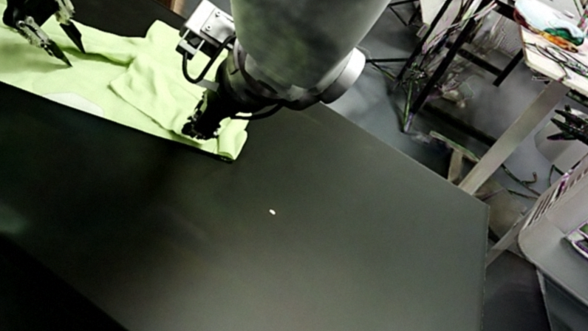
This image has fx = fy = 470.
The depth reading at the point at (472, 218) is 83.3 centimetres.
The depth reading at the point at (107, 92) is 69.6 centimetres.
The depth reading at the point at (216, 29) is 44.3 centimetres.
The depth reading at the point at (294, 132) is 81.9 centimetres.
